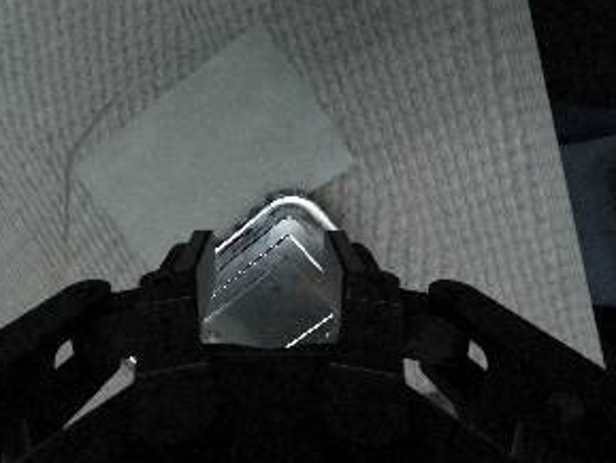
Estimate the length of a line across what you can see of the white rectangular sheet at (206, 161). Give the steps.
True size ≈ 21.5 cm
Endpoints: (117, 224), (309, 91)
Size in the image = √((309 − 117)² + (224 − 91)²) = 234 px
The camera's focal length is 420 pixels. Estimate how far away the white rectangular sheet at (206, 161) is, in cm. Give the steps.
Depth = focal length × true size ÷ size in the image = 420 × 21.5 ÷ 234 = 38.6 cm
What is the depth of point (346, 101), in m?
0.36
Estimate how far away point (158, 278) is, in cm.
11.2
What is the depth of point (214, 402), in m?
0.06
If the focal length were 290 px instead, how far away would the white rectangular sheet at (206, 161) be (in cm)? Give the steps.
Depth = focal length × true size ÷ size in the image = 290 × 21.5 ÷ 234 = 26.6 cm
